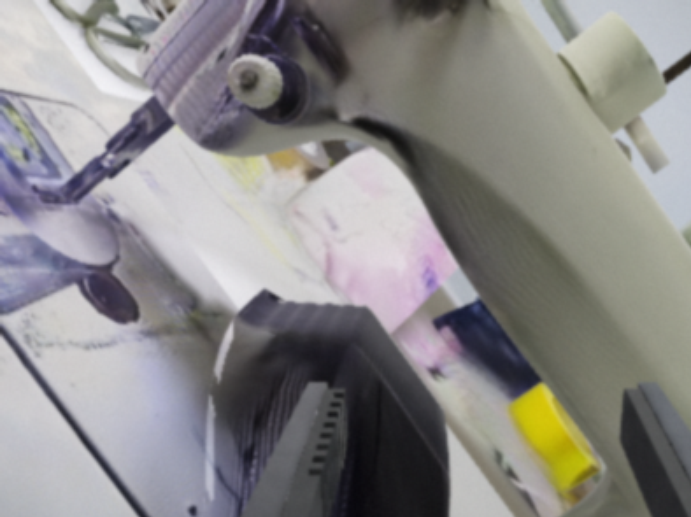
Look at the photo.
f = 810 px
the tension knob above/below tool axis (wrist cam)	up 0.053 m
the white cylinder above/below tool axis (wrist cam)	up 0.050 m
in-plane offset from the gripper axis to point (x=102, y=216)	left 0.180 m and down 0.018 m
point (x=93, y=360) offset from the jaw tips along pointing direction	0.166 m
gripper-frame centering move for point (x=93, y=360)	left 0.151 m and down 0.057 m
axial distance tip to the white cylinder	0.198 m
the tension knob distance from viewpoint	0.296 m
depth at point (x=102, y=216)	0.409 m
